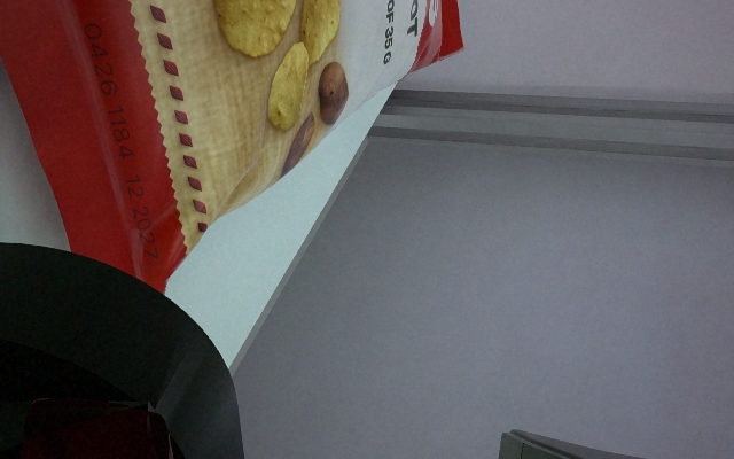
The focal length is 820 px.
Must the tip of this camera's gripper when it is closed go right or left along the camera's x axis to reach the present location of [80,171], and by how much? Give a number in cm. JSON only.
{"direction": "left", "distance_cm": 6.6}

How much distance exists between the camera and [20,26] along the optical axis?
195mm

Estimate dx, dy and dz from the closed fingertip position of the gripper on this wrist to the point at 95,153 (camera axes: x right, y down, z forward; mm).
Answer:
(-63, -50, 87)

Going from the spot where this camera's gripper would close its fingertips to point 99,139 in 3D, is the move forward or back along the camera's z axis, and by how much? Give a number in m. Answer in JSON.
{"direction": "forward", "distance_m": 0.087}

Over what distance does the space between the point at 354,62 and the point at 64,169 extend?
114 millimetres

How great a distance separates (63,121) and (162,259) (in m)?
0.052

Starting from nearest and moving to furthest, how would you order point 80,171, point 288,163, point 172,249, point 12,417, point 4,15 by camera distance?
1. point 12,417
2. point 4,15
3. point 80,171
4. point 172,249
5. point 288,163

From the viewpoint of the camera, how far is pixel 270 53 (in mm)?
238

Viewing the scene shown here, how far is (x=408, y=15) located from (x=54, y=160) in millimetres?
162

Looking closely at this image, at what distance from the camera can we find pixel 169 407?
0.018 metres

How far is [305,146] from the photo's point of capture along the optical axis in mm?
285

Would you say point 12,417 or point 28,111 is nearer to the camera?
point 12,417

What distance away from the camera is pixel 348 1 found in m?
0.275

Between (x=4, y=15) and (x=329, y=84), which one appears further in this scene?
(x=329, y=84)

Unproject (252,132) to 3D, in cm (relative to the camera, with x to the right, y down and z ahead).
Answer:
(-3.4, -2.9, 24.2)

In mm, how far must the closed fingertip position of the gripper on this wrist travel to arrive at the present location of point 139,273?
127

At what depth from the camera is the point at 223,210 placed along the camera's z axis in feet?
0.857

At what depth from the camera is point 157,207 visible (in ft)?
0.773

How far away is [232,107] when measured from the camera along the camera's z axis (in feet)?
0.763

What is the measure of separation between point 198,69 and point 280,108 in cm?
3.7

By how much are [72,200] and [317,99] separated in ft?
0.306

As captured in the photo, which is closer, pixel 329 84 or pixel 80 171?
pixel 80 171

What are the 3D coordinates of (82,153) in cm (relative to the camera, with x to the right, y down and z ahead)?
(-7.5, -2.0, 21.5)

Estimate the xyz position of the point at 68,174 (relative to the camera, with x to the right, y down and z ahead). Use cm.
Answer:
(-7.8, -1.4, 21.3)

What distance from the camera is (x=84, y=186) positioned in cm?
21.8

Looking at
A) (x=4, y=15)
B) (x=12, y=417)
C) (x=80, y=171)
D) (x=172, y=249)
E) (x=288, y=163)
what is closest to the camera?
(x=12, y=417)

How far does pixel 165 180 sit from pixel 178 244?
2.0cm
